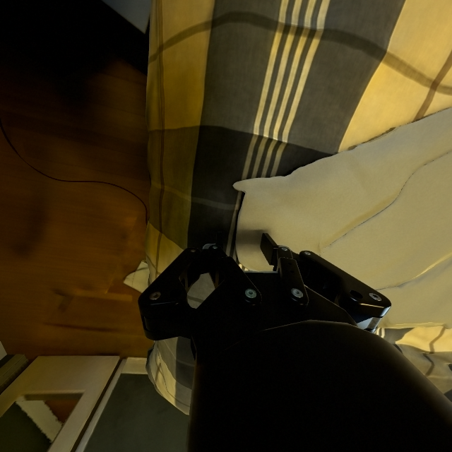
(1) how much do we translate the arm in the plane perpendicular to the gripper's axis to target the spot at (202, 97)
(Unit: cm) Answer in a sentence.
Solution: To center the spot at (202, 97) on the tool axis, the gripper moves 4.2 centimetres to the left and 14.7 centimetres up.
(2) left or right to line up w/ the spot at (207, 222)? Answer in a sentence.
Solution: With the gripper as reference, the spot at (207, 222) sits to the left.
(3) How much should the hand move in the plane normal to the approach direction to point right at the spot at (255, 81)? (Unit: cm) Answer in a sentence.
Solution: For a straight-on approach to the spot at (255, 81), shift the end effector 0.9 centimetres to the right and 15.5 centimetres up.
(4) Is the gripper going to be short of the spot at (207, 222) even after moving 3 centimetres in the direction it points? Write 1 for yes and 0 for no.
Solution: 0
